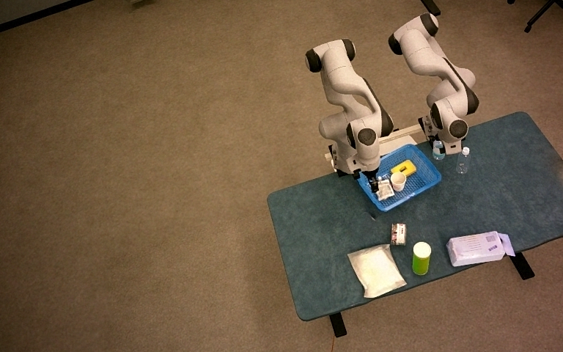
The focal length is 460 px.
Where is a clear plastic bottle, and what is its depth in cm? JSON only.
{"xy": [465, 166], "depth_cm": 220.5}
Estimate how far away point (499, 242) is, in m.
1.970
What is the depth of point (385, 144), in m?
3.132
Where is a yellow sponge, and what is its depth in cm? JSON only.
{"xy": [410, 166], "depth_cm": 232.3}
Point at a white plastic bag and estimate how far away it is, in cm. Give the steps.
Pixel: (377, 264)
Endpoints: (368, 247), (386, 292)
Size in the image = sqrt((386 - 368)**2 + (292 - 247)**2) = 48 px
Actual size ~ 23.0 cm
Depth = focal length * actual size / size in the image = 460 * 23.0 / 48 = 220.4 cm
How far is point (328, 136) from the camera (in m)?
2.125
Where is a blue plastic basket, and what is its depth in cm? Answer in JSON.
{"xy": [367, 191], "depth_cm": 221.5}
